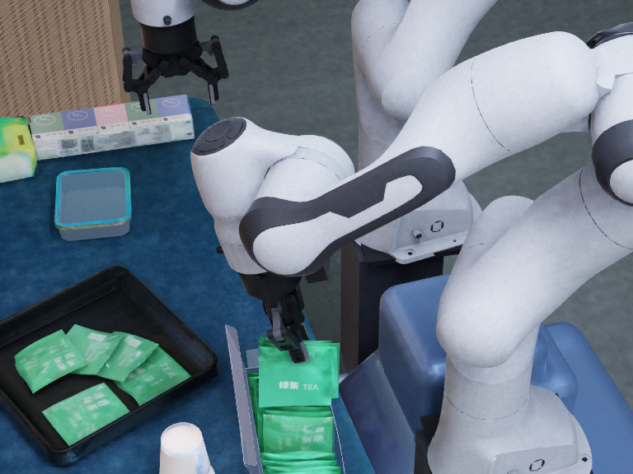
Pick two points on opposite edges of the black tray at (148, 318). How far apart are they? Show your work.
Actual size ≈ 28.1 cm
Opposite edges: (4, 409), (173, 312)
Size in the image = √((173 − 4)² + (409 − 312)²) = 195 px
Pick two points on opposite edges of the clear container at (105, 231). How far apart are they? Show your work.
Actual size ≈ 10.6 cm
Opposite edges: (61, 235), (129, 228)
Size in the image = √((129 − 61)² + (235 − 228)²) = 68 px
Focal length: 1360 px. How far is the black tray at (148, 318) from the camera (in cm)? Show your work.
Depth = focal length × actual size / size in the image = 1360 × 28.1 / 195 = 196.0 cm
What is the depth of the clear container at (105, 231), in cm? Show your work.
Depth = focal length × actual size / size in the image = 1360 × 10.6 / 68 = 212.0 cm
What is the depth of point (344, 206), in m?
1.419
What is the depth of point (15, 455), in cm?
183.5
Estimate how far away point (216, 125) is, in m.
1.546
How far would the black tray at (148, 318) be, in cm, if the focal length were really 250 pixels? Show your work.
Depth = focal length × actual size / size in the image = 250 × 28.1 / 195 = 36.0 cm
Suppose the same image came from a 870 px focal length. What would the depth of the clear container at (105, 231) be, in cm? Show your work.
Depth = focal length × actual size / size in the image = 870 × 10.6 / 68 = 135.6 cm
